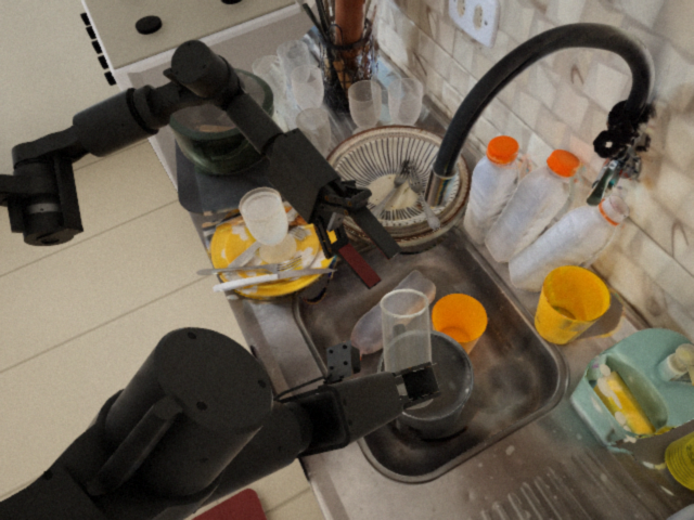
camera depth of the yellow cup @ (x=560, y=309)	0.82 m
straight-line distance the tap spout @ (x=545, y=39) to the spot at (x=350, y=360)	0.32 m
the clear glass @ (x=411, y=327) observed depth	0.57 m
estimated depth of the tap spout @ (x=545, y=39)	0.41 m
